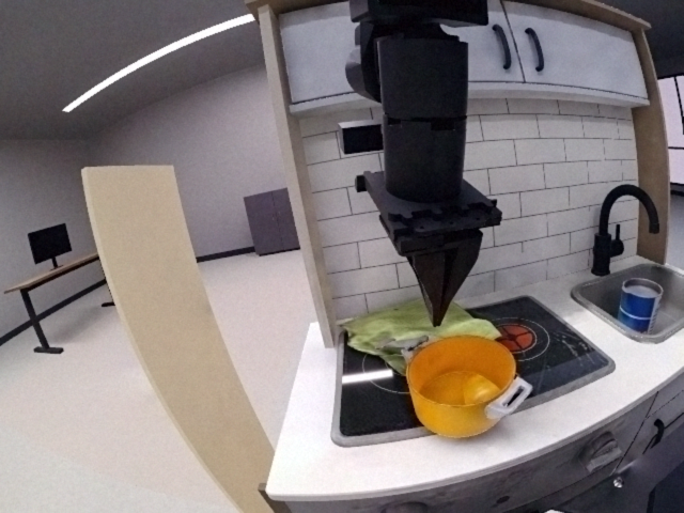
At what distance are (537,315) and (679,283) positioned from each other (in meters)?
0.310

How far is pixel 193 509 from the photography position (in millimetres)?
656

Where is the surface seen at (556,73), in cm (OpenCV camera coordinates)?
(28.9, -24.7, 27.8)

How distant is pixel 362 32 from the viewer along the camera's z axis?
174mm

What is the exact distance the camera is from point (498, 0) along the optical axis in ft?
0.839

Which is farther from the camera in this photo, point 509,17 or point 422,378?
point 509,17

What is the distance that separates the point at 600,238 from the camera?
35.2 centimetres

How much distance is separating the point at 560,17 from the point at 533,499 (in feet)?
1.991

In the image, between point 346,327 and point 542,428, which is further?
point 346,327

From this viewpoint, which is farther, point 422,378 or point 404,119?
point 422,378

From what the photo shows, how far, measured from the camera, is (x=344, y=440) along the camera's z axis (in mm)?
207

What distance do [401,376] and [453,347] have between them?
0.062 meters

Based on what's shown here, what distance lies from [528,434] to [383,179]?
23.0 centimetres

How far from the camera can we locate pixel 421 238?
0.578ft

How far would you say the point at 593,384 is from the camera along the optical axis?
0.609ft

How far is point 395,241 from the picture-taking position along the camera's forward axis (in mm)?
182

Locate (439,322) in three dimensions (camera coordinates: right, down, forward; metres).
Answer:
(0.078, 0.053, 0.228)
